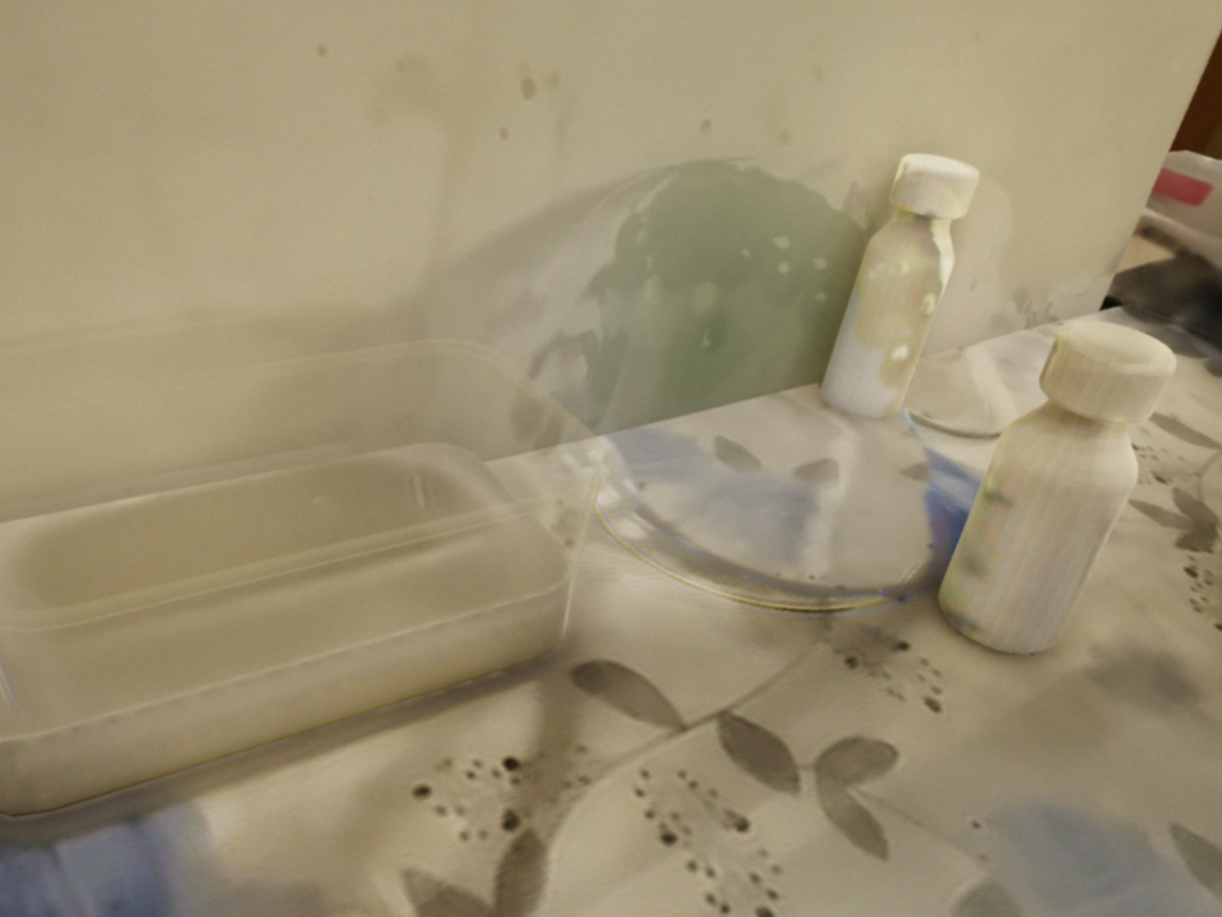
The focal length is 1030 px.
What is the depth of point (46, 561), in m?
0.280
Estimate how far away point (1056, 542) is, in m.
0.304
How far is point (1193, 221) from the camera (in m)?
0.560
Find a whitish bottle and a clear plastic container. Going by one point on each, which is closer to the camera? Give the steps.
Whitish bottle: pixel (876, 339), depth ≈ 43.4 cm
Clear plastic container: pixel (175, 509), depth ≈ 30.5 cm
Comparison: 30.5 < 43.4
Answer: clear plastic container
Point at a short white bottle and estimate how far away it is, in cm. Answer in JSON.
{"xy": [1034, 548], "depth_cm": 30.7}
